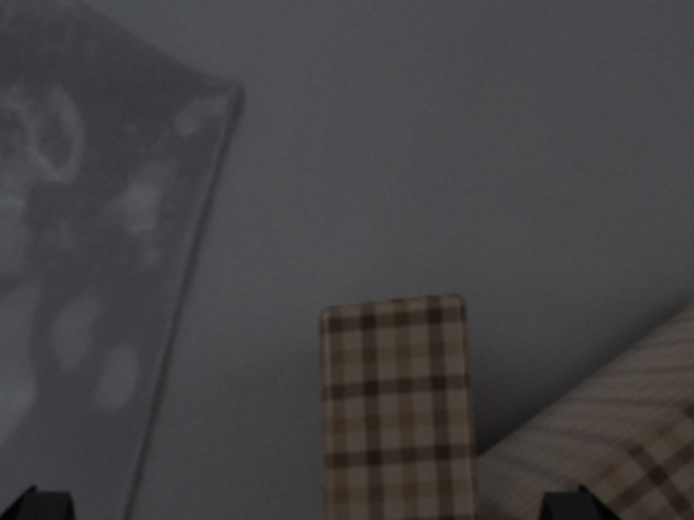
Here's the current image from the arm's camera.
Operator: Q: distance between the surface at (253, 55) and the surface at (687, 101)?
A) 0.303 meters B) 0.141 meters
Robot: B) 0.141 meters
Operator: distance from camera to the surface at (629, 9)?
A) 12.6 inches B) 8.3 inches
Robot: A) 12.6 inches
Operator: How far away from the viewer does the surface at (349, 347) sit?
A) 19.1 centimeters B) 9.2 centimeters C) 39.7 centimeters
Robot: A) 19.1 centimeters
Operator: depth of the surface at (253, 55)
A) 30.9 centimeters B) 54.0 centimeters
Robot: A) 30.9 centimeters
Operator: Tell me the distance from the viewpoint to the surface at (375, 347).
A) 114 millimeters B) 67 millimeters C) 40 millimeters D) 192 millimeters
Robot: D) 192 millimeters
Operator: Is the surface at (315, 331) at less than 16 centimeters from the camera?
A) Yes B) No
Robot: B) No
